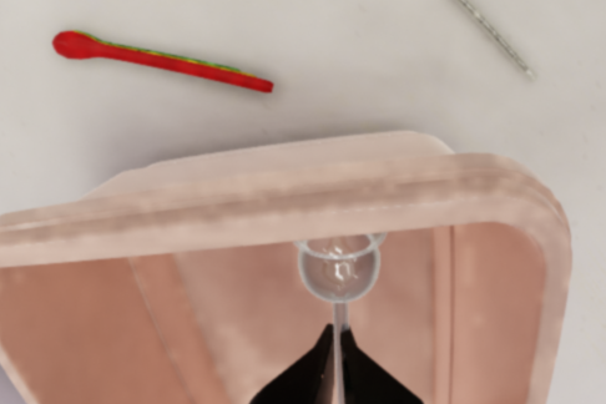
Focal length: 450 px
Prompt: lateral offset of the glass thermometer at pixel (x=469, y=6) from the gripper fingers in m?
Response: right by 0.064

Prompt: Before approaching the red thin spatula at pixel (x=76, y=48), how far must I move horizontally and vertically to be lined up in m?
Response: left by 0.153, up by 0.158

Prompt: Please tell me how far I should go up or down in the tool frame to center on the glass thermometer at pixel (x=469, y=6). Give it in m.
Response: up by 0.169

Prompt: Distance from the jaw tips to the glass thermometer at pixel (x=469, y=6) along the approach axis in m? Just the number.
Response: 0.028

